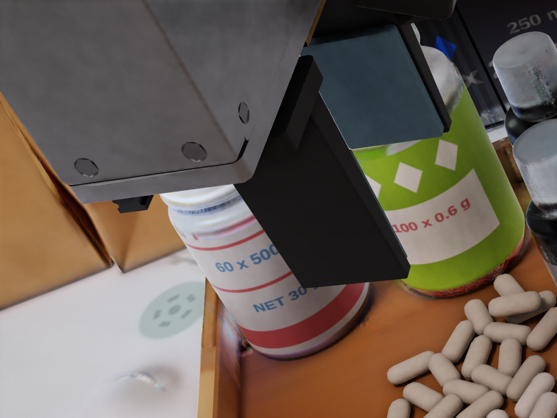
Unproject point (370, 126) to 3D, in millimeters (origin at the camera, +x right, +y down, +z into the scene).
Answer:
(26, -23, 459)

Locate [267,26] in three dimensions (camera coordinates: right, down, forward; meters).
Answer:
(-0.002, -0.039, 0.355)

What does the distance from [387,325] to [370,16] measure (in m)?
0.200

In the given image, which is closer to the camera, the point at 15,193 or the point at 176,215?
the point at 176,215

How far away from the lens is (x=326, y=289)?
60.6 cm

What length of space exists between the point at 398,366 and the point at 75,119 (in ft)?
0.862

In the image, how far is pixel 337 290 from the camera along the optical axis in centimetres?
60.9

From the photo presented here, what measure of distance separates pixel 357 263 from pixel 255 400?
20.0 centimetres

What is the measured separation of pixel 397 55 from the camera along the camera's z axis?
1.437 ft

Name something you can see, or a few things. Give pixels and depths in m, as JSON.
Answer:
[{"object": "pill", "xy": [512, 366], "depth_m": 0.553}, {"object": "clear ribbed organizer bin", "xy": [454, 30], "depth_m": 0.666}]

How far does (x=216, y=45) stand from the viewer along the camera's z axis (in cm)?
33.4

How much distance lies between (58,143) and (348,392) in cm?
26.5

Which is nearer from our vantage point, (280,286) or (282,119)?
(282,119)

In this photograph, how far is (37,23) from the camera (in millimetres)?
324

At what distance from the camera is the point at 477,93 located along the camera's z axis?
0.683 metres

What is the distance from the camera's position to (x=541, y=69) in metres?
0.495

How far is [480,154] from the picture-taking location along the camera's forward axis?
1.910 ft

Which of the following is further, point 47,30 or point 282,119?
point 282,119
